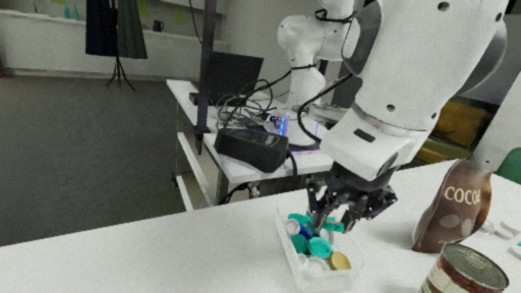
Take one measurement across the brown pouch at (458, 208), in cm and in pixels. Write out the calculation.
Physical size ≈ 19.9 cm
Endpoints: (432, 253), (483, 166)
Size in the image = sqrt((483 - 432)^2 + (253 - 166)^2) = 101 px
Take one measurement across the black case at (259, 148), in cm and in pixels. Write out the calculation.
Physical size ≈ 25.5 cm
Endpoints: (219, 128), (296, 167)
Size in the image = sqrt((296 - 219)^2 + (167 - 128)^2) = 86 px
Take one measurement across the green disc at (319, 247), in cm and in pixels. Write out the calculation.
Physical size ≈ 4.3 cm
Endpoints: (309, 242), (330, 253)
Size in the image = sqrt((330 - 309)^2 + (253 - 242)^2) = 24 px
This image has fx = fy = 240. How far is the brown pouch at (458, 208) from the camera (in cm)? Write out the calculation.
Depth = focal length * physical size / size in the image = 240 * 19.9 / 101 = 47.3 cm
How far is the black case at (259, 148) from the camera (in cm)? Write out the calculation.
Depth = focal length * physical size / size in the image = 240 * 25.5 / 86 = 71.2 cm
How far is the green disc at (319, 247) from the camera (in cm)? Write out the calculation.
Depth = focal length * physical size / size in the image = 240 * 4.3 / 24 = 43.0 cm
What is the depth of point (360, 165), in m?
0.230
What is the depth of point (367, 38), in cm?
26.2
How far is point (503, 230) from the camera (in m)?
0.597
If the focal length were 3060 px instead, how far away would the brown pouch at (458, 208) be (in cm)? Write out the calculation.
Depth = focal length * physical size / size in the image = 3060 * 19.9 / 101 = 602.9 cm
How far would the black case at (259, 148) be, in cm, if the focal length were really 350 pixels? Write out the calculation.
Depth = focal length * physical size / size in the image = 350 * 25.5 / 86 = 103.8 cm
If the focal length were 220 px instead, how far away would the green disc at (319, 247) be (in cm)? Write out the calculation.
Depth = focal length * physical size / size in the image = 220 * 4.3 / 24 = 39.4 cm
